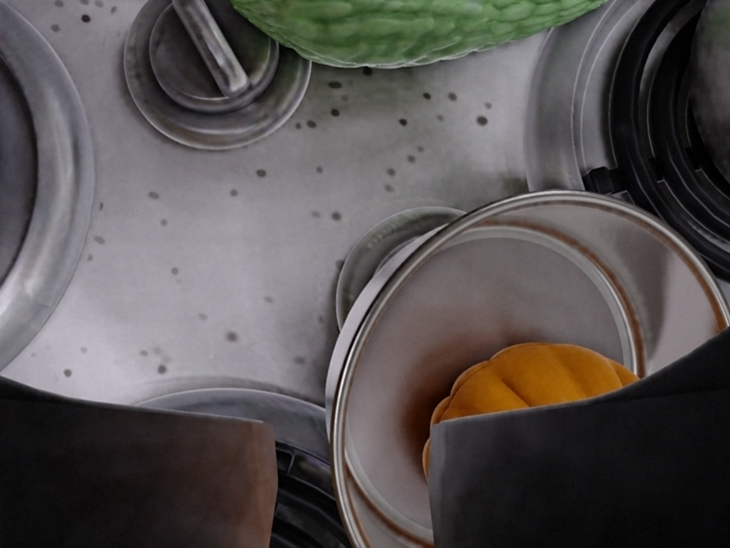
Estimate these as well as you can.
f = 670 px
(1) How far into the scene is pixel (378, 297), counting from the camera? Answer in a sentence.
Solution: The scene depth at pixel (378, 297) is 12.3 cm.
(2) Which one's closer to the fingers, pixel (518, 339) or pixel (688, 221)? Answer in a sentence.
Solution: Comparing distances from the fingertips to pixel (518, 339) and to pixel (688, 221), the shorter one belongs to pixel (518, 339).
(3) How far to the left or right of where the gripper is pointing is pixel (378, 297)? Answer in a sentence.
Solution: The arm's lateral step to align the jaws with pixel (378, 297) is 0.4 cm right.
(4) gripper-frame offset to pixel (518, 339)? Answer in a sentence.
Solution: The hand-frame displacement from the fingertips to pixel (518, 339) is 3.9 cm right, 2.3 cm down and 6.3 cm forward.
